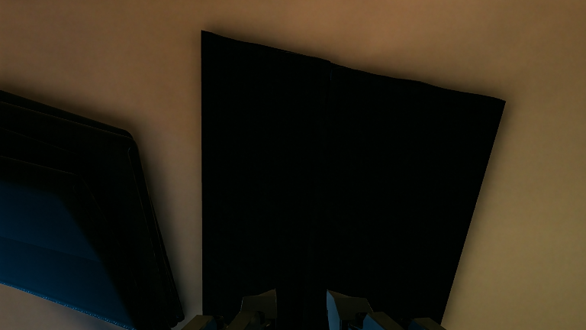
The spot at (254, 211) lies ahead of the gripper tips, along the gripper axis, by 7.3 centimeters.
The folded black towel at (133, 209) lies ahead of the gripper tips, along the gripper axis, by 9.4 centimeters.
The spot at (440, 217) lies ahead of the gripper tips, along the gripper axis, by 2.0 centimeters.
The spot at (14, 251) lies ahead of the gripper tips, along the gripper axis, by 13.8 centimeters.
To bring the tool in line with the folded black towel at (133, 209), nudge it left.
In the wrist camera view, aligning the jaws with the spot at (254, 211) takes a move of 2.3 centimeters to the left and 2.6 centimeters up.
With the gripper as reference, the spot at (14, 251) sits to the left.
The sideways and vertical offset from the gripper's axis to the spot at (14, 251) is 19.3 centimeters to the left and 1.1 centimeters down.
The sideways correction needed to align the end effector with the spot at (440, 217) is 6.9 centimeters to the right.
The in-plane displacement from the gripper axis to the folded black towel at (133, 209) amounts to 9.9 centimeters to the left and 2.4 centimeters up.
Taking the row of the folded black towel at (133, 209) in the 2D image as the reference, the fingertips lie below it.
